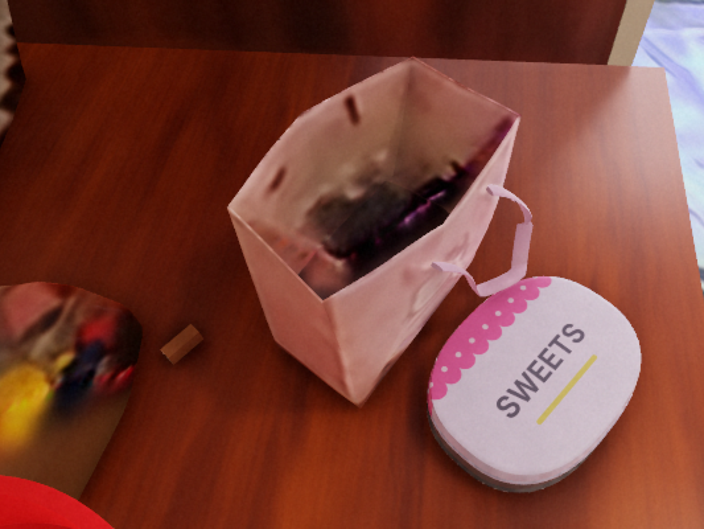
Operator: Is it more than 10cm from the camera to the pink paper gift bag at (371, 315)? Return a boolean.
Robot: true
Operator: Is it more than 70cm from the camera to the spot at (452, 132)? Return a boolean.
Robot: false
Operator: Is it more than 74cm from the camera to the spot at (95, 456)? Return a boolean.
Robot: false
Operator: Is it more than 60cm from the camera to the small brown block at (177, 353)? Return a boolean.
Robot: false
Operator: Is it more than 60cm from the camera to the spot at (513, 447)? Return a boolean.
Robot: false
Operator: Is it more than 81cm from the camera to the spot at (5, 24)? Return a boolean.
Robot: false
